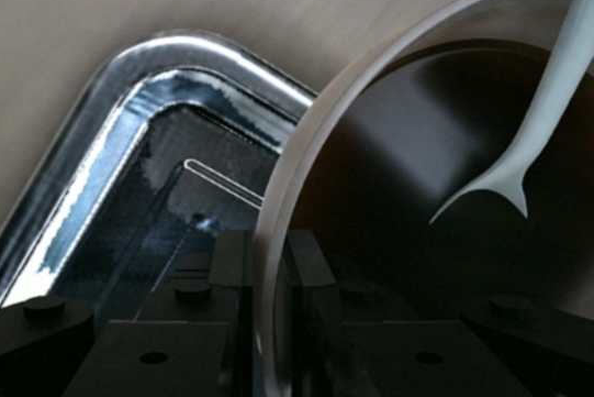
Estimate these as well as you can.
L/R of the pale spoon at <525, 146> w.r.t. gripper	right
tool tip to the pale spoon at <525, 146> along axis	0.4 inches
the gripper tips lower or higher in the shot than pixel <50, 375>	higher
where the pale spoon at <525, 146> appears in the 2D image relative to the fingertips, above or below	above
